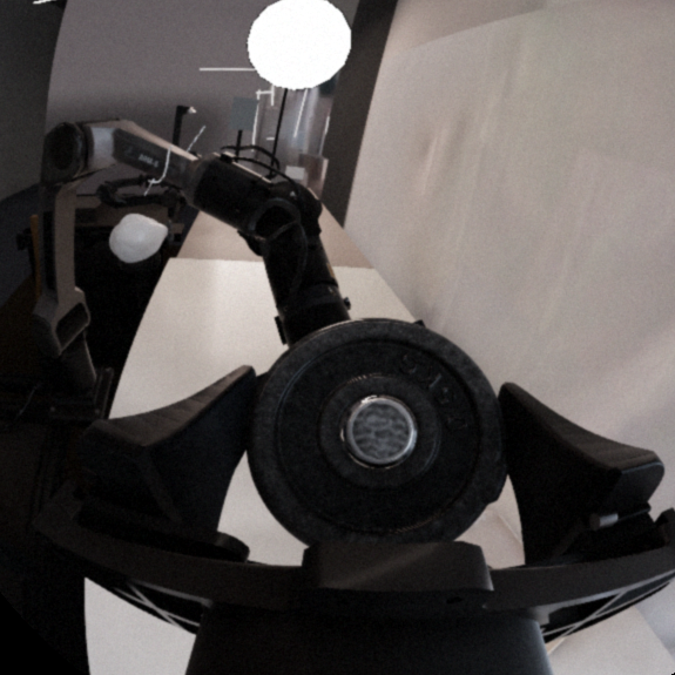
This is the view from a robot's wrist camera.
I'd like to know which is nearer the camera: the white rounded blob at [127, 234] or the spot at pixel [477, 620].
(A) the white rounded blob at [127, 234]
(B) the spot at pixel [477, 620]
B
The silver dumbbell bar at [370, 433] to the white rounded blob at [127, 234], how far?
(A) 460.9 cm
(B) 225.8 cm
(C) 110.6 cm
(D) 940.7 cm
C
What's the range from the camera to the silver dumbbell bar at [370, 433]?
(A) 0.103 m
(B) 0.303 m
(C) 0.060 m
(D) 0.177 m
A
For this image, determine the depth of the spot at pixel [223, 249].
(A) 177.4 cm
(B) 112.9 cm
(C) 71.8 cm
B
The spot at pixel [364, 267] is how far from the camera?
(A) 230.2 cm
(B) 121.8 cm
B
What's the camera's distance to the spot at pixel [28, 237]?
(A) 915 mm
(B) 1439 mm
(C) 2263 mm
A
